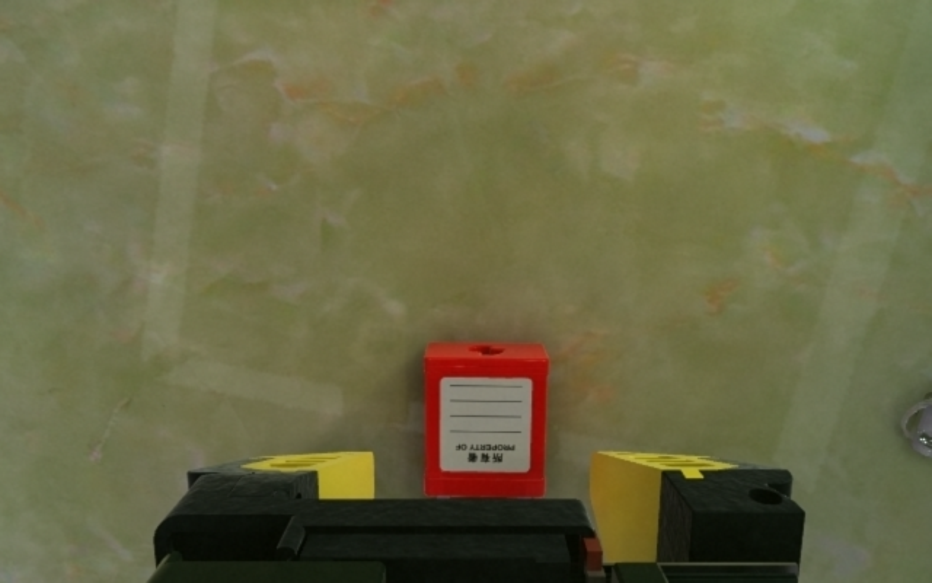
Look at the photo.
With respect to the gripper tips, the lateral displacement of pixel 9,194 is 15 centimetres left.
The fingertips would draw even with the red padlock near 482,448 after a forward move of 1 centimetre.
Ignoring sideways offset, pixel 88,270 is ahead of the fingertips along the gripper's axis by 3 centimetres.
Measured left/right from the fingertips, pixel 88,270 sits 13 centimetres left.
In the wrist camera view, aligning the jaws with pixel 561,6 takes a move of 2 centimetres right and 14 centimetres up.
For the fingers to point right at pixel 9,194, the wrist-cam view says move up.
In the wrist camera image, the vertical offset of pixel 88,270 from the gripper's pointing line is 6 centimetres up.
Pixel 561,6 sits 20 centimetres from the camera.
